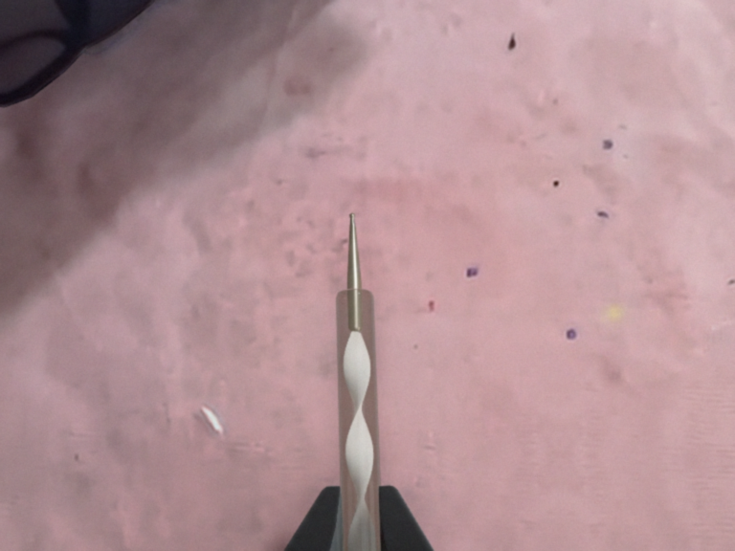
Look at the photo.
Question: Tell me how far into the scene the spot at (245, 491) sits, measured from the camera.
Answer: 5.2 inches or so.

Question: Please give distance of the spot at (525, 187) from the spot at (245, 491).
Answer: Approximately 4.0 inches.

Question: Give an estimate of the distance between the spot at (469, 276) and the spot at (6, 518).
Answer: They're about 4.8 inches apart.

